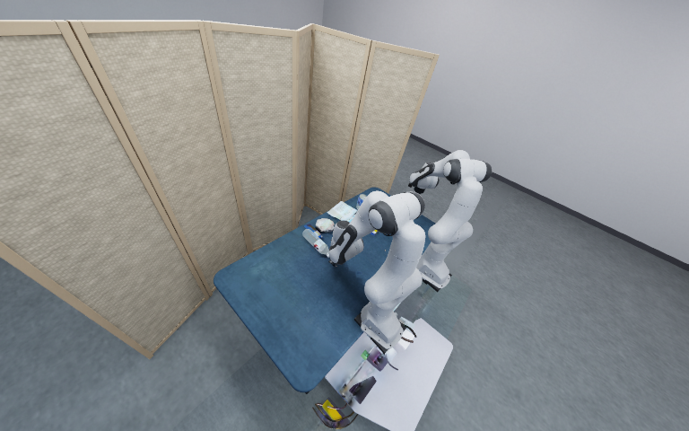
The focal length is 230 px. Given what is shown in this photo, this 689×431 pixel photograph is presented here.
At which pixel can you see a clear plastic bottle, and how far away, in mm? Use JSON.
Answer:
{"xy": [309, 233], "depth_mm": 1441}

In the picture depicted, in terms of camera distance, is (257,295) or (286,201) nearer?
(257,295)

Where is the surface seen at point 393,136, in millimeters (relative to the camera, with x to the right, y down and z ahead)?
(397, -638, 1878)

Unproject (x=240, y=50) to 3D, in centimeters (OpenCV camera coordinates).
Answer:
(-52.8, -83.8, 117.7)

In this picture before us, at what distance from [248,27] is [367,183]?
1.421 metres

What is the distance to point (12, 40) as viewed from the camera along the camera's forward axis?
61.2cm

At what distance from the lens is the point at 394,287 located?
33.59 inches

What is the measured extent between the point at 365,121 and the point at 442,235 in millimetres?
1120

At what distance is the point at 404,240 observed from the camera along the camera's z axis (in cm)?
75.5

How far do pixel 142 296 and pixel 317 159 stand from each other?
1652mm

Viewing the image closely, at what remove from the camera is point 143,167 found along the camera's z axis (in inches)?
40.49

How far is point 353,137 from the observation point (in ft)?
6.284

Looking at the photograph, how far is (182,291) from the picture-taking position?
1553 mm

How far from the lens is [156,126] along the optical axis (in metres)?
1.016

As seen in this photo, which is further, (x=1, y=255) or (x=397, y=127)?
(x=397, y=127)

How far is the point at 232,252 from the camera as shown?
1929 millimetres

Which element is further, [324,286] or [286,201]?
[286,201]

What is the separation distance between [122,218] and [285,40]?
120.0cm
